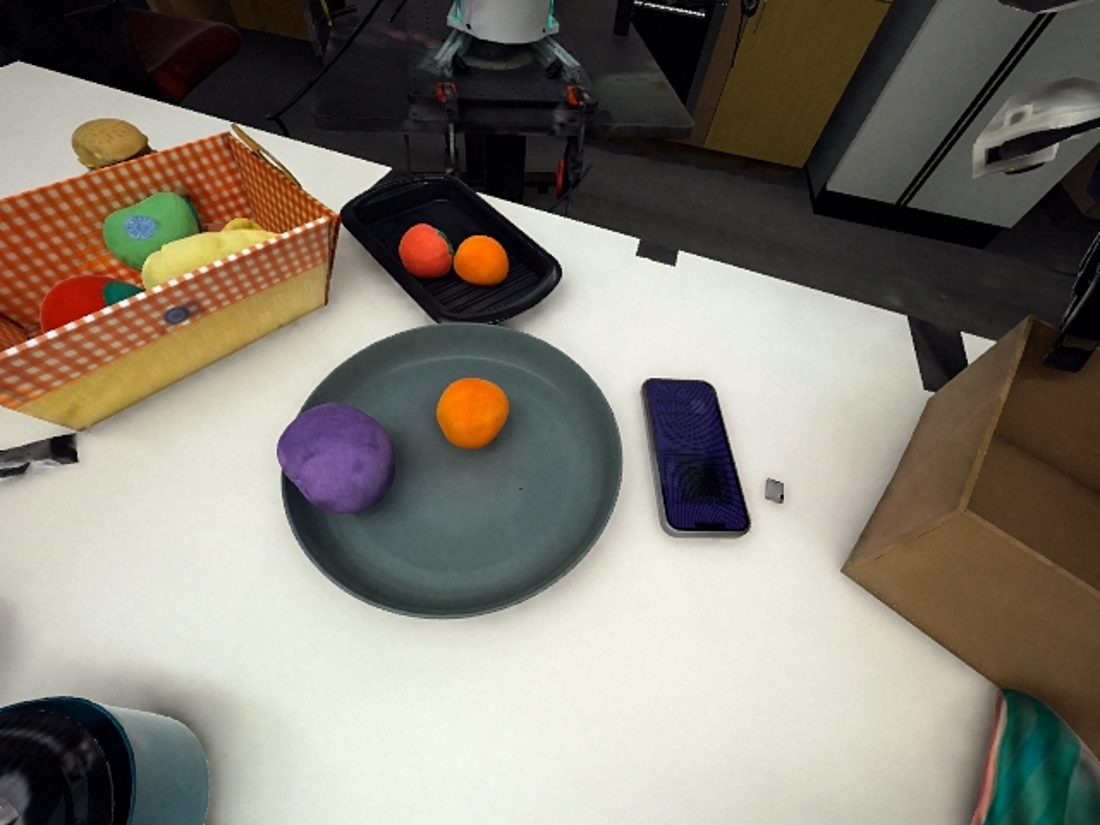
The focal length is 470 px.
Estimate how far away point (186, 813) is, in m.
0.231
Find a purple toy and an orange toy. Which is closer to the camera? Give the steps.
Purple toy: at (330, 473), depth ≈ 30.1 cm
Orange toy: at (480, 415), depth ≈ 35.5 cm
Compare the depths: 30.1 < 35.5
Answer: purple toy
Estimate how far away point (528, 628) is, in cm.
31.9
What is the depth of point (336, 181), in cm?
58.9
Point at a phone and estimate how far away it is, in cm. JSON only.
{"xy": [683, 497], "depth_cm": 37.1}
